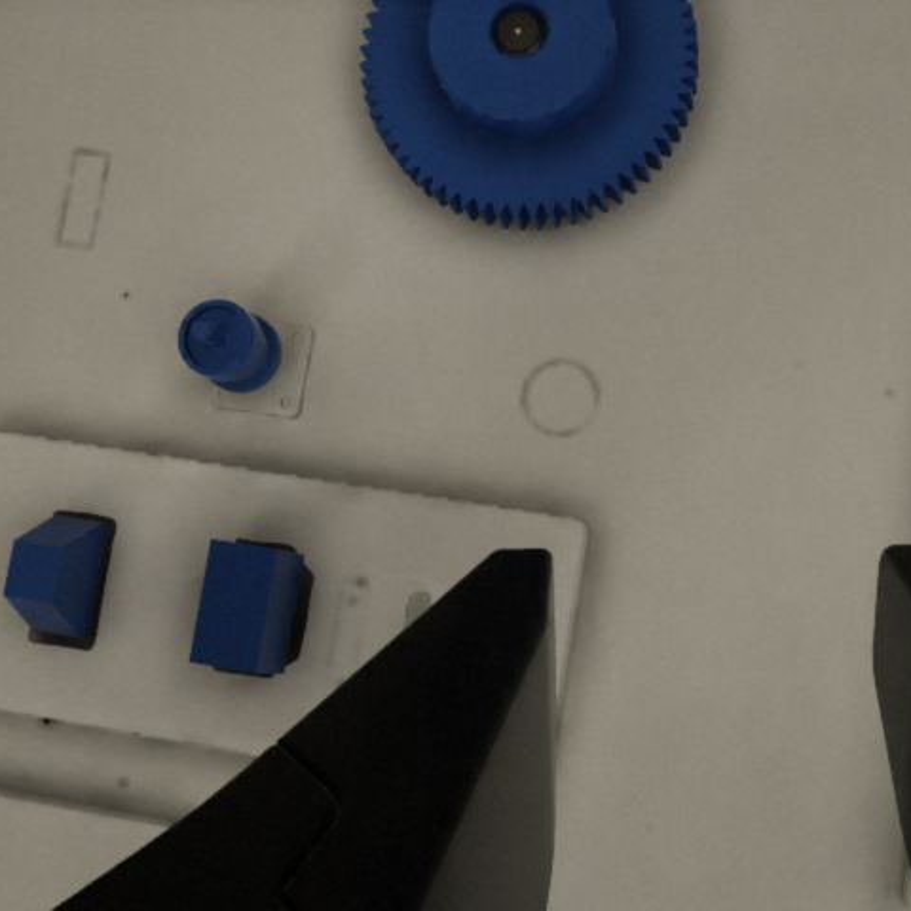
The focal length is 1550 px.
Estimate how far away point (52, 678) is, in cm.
28.1
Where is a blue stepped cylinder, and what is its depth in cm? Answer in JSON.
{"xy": [230, 355], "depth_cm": 26.8}
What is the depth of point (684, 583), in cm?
27.9
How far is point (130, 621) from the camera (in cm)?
28.1
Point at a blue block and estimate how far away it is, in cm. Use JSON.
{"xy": [37, 572], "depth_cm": 26.7}
